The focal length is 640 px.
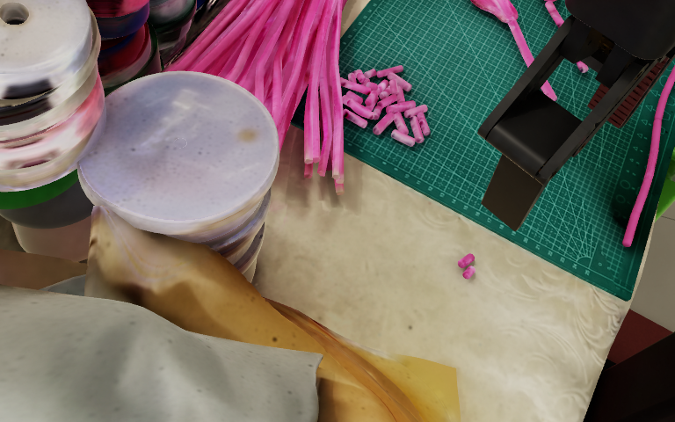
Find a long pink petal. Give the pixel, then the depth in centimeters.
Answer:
[504, 13], 58.9 centimeters

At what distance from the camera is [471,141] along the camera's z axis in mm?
517

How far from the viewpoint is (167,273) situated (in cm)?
30.4

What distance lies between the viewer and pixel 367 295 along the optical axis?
0.435m

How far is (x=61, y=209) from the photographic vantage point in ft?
1.162

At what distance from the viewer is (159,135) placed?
1.029ft

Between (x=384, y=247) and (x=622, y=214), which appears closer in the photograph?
(x=384, y=247)

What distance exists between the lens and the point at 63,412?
243 millimetres

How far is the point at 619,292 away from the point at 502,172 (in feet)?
0.754

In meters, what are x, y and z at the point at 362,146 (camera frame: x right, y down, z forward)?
(0.020, -0.050, 0.496)

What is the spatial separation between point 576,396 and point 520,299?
0.073 m

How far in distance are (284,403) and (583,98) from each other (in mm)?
416

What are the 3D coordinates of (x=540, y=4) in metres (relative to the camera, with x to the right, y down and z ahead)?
(0.198, -0.201, 0.622)

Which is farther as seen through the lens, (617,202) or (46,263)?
(617,202)

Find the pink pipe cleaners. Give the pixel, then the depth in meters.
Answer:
(251, 76), 0.449 meters

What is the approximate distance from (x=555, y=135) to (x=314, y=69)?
0.264 m

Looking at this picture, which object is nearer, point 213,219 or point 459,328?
point 213,219

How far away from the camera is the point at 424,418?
38.8 cm

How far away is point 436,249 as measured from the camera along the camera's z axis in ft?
1.519
